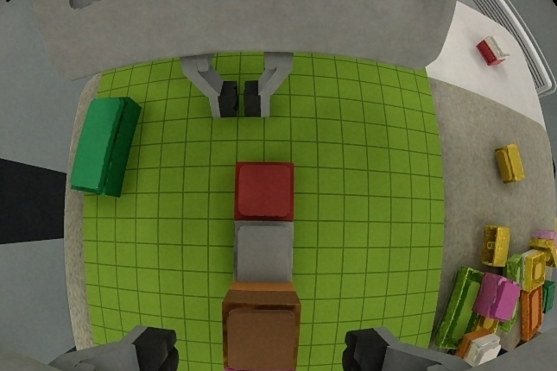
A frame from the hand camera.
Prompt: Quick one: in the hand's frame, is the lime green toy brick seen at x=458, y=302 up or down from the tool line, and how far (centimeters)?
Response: 1.7 cm down

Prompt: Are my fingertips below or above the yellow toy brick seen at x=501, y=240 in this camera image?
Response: below

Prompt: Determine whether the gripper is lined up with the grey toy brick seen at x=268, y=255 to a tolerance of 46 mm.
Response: yes

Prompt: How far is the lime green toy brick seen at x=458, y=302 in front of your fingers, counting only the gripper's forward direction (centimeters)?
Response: 6.2 cm

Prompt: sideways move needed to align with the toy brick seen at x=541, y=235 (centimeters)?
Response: 27.4 cm right

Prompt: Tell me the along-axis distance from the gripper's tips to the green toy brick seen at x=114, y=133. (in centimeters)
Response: 5.0 cm

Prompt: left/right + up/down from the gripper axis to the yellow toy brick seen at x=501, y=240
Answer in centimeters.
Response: 19.2 cm right; 3.1 cm up

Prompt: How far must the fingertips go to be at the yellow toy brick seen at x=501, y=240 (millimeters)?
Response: 201 mm

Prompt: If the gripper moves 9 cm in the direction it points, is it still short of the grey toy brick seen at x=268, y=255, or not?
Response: no

